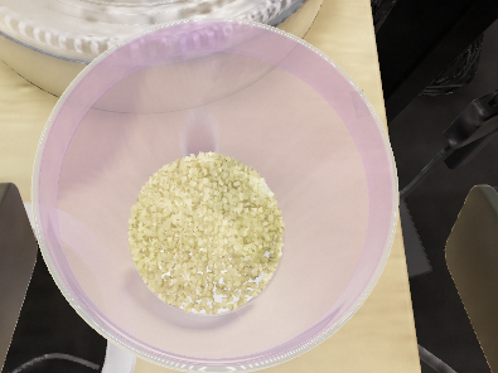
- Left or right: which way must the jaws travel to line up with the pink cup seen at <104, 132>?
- Left
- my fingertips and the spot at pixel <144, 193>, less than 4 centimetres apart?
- No
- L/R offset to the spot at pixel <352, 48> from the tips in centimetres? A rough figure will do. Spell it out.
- Right by five centimetres
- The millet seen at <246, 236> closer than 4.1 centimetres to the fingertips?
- No
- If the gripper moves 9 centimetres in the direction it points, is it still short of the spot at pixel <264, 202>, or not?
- No
